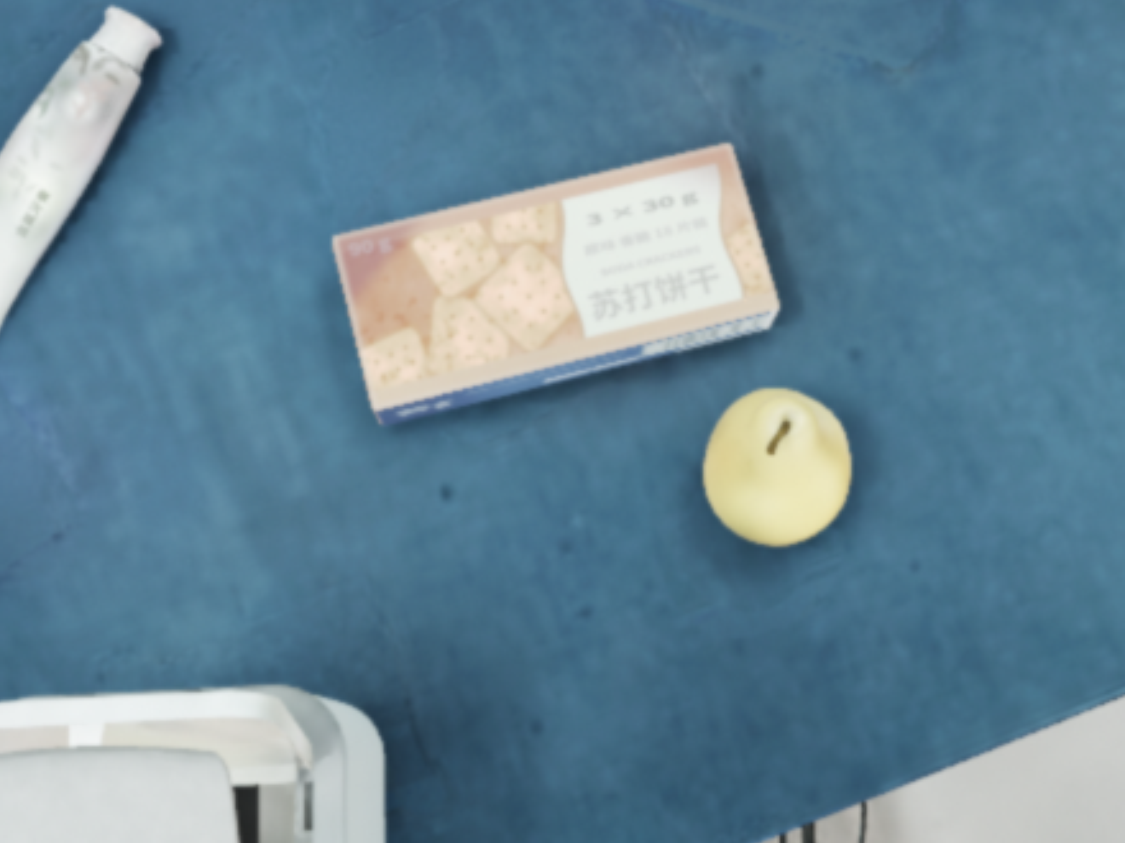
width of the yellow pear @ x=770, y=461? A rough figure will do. To fit around the yellow pear @ x=770, y=461, the fingers should spread 7 centimeters.
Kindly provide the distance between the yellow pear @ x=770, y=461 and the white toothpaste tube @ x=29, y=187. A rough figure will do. The distance of the yellow pear @ x=770, y=461 from the white toothpaste tube @ x=29, y=187 is about 38 centimeters.
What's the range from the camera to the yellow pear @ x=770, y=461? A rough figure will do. Looking through the camera, the yellow pear @ x=770, y=461 is about 70 centimeters away.
